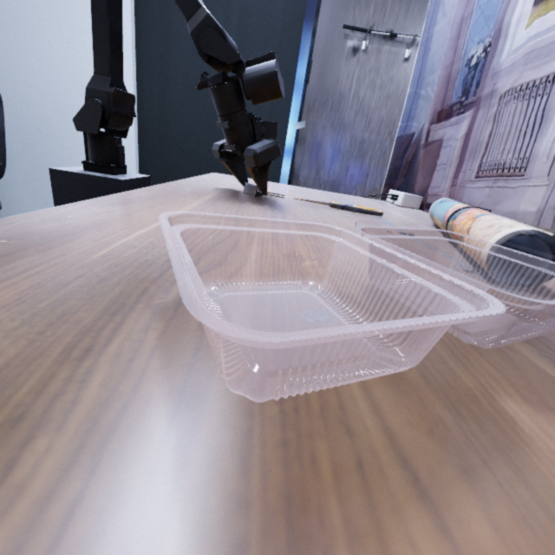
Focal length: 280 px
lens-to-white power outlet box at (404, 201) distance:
0.96 m
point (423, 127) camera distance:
1.02 m
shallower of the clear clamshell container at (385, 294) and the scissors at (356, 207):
The clear clamshell container
